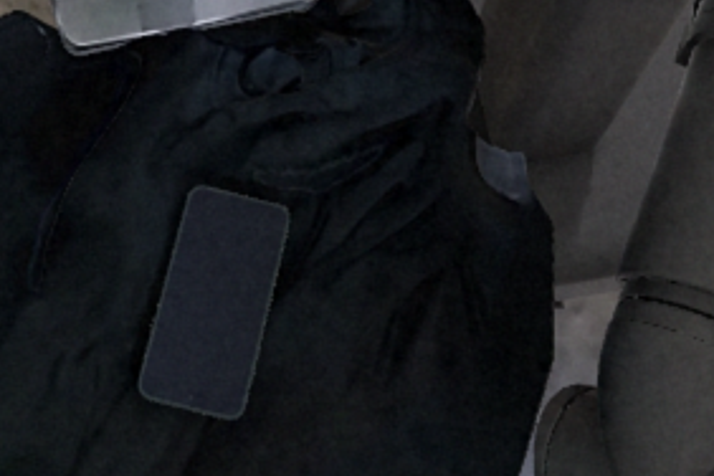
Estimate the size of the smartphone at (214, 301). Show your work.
True size ~ 15.9 cm
Endpoints: (188, 410), (241, 195)
Size in the image = sqrt((241 - 188)**2 + (410 - 195)**2) = 221 px
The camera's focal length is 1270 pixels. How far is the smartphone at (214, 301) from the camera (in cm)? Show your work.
Distance from the camera = focal length * true size / size in the image = 1270 * 15.9 / 221 = 91.4 cm
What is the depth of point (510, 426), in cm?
96.5
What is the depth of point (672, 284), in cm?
62.3
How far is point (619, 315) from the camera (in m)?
0.641
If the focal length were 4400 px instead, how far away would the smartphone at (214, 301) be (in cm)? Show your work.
Distance from the camera = focal length * true size / size in the image = 4400 * 15.9 / 221 = 316.6 cm
